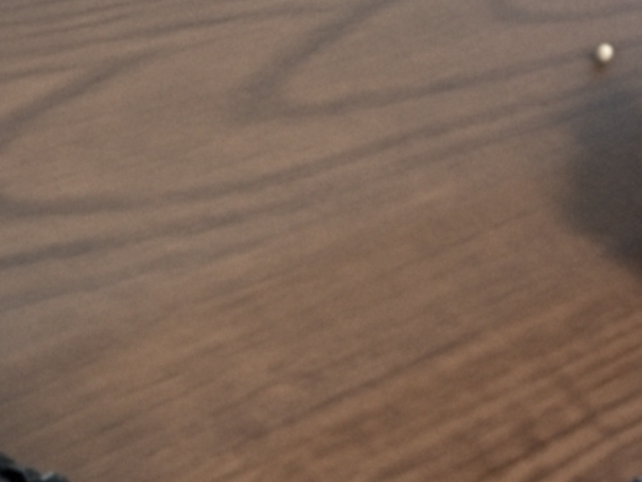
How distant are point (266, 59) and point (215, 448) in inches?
6.73

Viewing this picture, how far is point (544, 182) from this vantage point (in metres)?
0.34

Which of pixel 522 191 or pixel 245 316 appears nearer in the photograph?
pixel 245 316

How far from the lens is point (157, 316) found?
0.27 metres

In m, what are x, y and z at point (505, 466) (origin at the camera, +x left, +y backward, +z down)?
(-0.051, -0.254, 0.062)

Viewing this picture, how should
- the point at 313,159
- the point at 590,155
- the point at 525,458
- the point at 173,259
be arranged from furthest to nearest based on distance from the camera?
the point at 590,155
the point at 313,159
the point at 173,259
the point at 525,458

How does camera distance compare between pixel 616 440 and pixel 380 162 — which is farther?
pixel 380 162

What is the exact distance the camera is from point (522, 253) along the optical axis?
31.3 cm

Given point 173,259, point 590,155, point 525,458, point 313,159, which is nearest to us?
point 525,458

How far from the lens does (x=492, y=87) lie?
1.226 feet

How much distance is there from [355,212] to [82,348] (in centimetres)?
10.4

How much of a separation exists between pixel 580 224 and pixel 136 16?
18.3 cm

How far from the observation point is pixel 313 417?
252mm

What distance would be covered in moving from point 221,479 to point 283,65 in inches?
7.02

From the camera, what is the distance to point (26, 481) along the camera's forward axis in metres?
0.05

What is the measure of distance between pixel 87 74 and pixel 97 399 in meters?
0.14

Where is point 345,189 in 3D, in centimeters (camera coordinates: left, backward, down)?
(-0.8, -31.7, -1.7)

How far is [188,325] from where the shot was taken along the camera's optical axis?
265 mm

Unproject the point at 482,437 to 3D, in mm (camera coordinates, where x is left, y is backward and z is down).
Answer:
(-45, -259, 55)

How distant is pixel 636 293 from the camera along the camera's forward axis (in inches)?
12.22

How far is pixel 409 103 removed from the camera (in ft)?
1.17

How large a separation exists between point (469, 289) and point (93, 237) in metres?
0.12

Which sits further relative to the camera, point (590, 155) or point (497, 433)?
point (590, 155)
